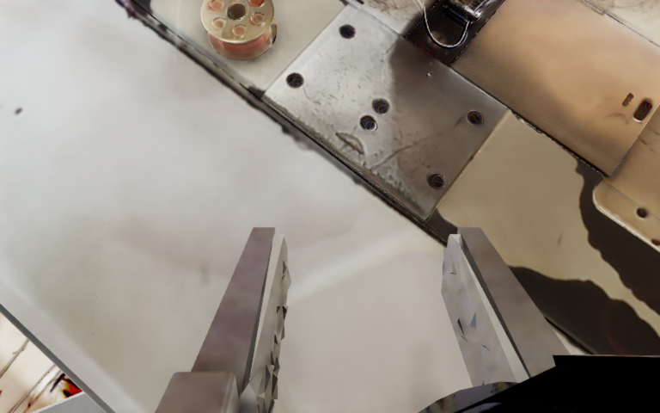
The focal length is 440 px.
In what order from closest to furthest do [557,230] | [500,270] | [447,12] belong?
[500,270]
[557,230]
[447,12]

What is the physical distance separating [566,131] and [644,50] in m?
0.048

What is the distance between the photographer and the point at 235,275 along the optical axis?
74 millimetres

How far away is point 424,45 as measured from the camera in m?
0.165

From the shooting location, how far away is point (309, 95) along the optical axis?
15.8 centimetres

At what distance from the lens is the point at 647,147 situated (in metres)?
0.161

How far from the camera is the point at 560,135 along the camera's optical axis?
6.13 inches

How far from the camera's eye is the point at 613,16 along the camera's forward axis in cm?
17.0

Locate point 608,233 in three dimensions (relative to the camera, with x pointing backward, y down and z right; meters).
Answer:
(-0.146, 0.009, 0.094)

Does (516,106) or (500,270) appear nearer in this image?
(500,270)

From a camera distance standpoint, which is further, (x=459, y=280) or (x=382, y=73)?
(x=382, y=73)

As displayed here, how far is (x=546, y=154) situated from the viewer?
154 mm

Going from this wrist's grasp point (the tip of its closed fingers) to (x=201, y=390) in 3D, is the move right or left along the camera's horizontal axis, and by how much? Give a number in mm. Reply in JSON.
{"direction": "left", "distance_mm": 22}

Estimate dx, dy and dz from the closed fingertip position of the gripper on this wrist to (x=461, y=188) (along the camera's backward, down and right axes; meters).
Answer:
(-0.059, -0.018, 0.038)

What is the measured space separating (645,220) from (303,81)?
13.1 cm

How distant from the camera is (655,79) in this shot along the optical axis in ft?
0.533

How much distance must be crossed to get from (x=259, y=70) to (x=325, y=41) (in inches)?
1.08

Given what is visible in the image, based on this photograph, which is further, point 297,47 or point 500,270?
point 297,47

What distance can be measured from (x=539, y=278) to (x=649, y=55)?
9.9 centimetres

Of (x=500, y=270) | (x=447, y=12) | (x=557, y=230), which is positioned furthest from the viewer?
(x=447, y=12)

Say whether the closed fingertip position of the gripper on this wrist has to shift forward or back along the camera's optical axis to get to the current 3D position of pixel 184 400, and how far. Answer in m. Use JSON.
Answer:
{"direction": "back", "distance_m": 0.044}

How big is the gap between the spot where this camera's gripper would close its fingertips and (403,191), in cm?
6.3

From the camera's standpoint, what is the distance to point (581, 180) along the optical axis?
0.151 metres

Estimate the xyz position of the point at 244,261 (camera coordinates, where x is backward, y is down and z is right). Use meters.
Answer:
(-0.078, 0.010, -0.015)

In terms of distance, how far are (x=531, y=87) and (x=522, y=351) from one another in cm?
12.9

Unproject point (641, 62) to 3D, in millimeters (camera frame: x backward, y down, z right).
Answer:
(-164, -54, 118)

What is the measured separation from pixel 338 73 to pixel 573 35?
92 millimetres
